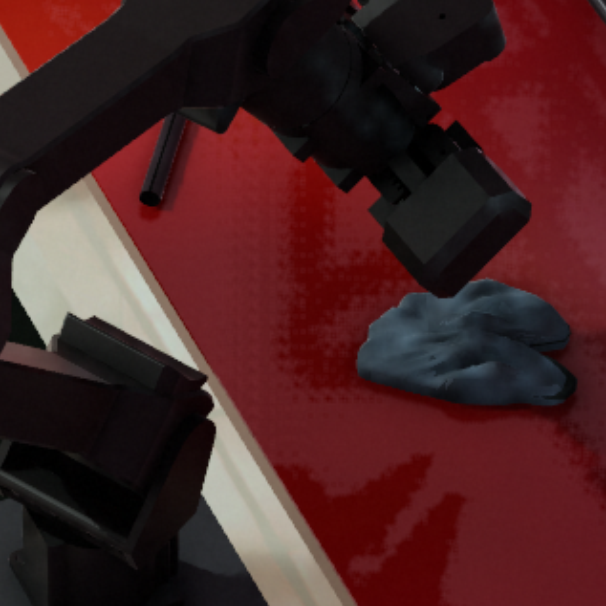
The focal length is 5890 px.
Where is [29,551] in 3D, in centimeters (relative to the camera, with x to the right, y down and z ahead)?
(-12.8, 11.6, 275.9)

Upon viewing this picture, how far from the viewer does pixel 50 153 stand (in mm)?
2490

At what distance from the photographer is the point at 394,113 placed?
107.15 inches

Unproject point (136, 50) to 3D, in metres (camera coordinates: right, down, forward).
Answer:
(-0.072, -0.109, 2.551)

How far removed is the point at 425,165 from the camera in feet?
8.991

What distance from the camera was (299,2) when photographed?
259.8 cm

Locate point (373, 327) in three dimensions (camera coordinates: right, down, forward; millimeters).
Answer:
(35, 12, 2894)

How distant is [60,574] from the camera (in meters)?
2.742

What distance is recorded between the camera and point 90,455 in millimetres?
2664

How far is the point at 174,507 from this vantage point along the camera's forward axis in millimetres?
2718

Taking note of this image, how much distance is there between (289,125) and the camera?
2.688 meters

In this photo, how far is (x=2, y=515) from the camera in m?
2.822
